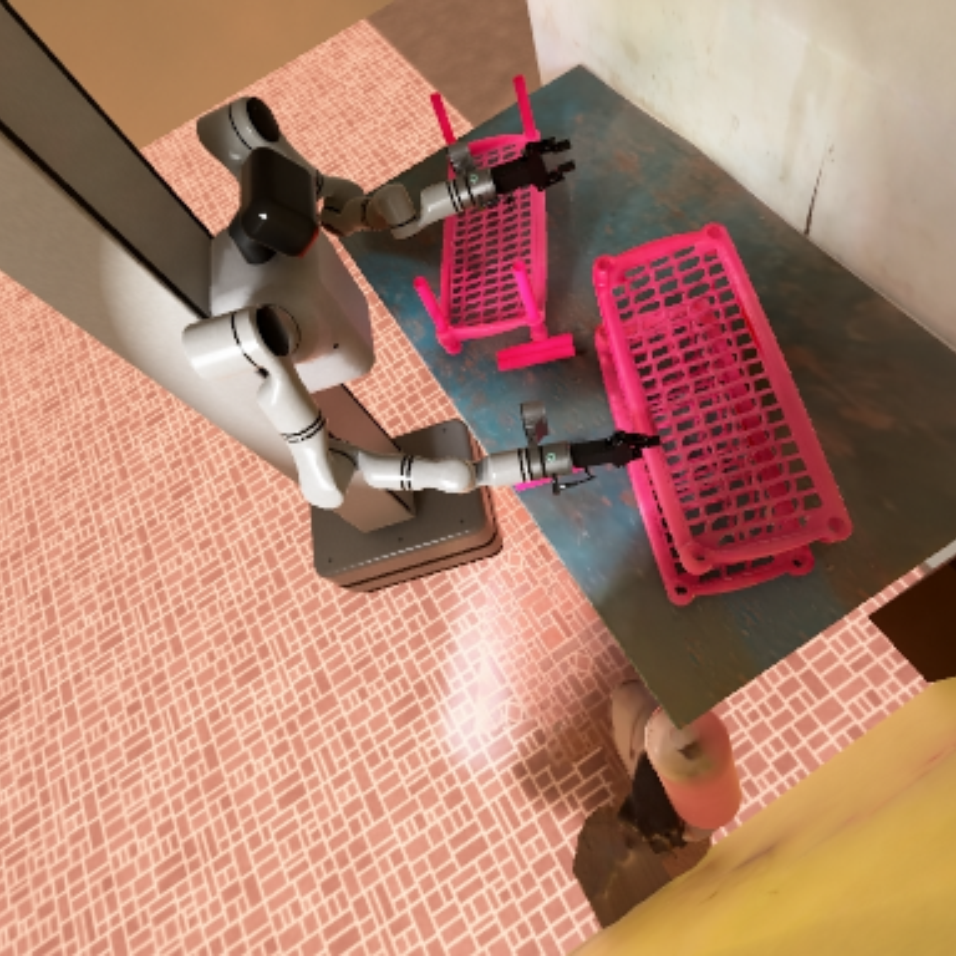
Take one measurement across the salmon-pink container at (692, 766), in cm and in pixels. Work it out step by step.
Actual size ≈ 15.1 cm
Endpoints: (657, 774), (734, 757)
Size in pixels = sqrt((734 - 657)^2 + (774 - 757)^2) = 79 px
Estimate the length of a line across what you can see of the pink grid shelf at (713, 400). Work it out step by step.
Actual size ≈ 26.0 cm
Endpoints: (635, 427), (791, 375)
Size in pixels = sqrt((791 - 635)^2 + (427 - 375)^2) = 164 px
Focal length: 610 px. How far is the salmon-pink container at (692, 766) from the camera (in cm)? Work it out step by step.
Depth = focal length * actual size / size in pixels = 610 * 15.1 / 79 = 116.6 cm
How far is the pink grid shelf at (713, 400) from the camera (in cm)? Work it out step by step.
Depth = focal length * actual size / size in pixels = 610 * 26.0 / 164 = 96.7 cm
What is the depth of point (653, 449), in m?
0.969
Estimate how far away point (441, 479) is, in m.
0.942
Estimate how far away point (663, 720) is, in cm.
124.0
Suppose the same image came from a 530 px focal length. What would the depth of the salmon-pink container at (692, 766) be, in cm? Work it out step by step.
Depth = focal length * actual size / size in pixels = 530 * 15.1 / 79 = 101.3 cm
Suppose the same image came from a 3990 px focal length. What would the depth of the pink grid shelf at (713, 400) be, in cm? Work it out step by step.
Depth = focal length * actual size / size in pixels = 3990 * 26.0 / 164 = 632.6 cm
